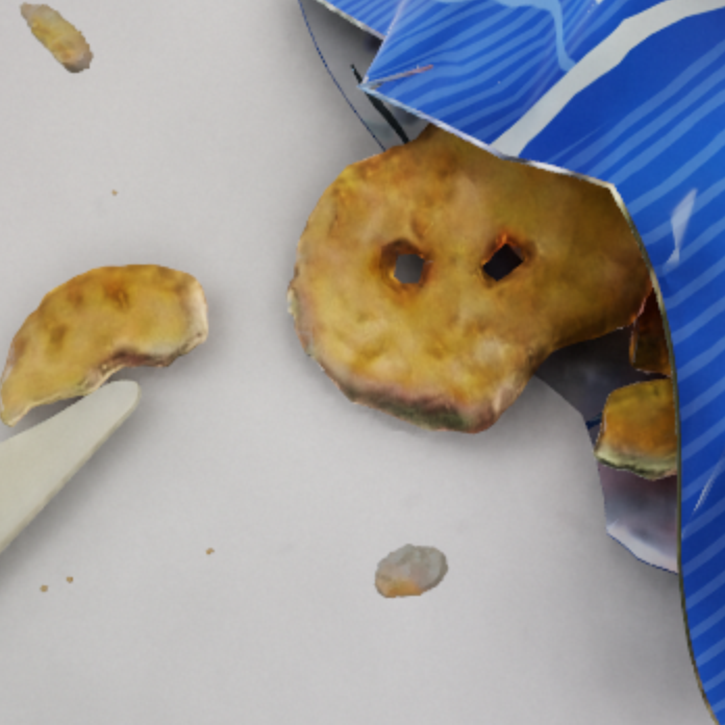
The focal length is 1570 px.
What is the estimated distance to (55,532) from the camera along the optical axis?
23.1 cm

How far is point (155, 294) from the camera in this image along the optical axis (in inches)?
9.18

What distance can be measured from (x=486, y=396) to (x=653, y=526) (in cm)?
3.0

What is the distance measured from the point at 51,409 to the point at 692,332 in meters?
0.099

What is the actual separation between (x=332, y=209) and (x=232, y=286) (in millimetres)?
19

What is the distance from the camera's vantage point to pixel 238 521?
0.752 feet

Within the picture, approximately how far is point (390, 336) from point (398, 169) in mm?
24

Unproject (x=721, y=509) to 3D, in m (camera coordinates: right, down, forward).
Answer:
(0.043, 0.018, 0.186)

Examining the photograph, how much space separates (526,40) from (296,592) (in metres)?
0.083

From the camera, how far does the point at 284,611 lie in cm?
22.6

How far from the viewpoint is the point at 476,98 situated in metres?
0.200

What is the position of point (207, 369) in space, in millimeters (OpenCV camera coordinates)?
(-23, 1, 235)

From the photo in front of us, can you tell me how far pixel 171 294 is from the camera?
0.765 ft

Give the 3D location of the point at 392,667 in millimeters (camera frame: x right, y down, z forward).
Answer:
(4, 44, 222)

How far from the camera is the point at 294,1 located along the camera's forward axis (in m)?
0.248

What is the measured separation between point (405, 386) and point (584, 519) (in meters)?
0.032

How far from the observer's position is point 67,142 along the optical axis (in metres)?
0.245

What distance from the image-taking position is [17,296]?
0.240 meters
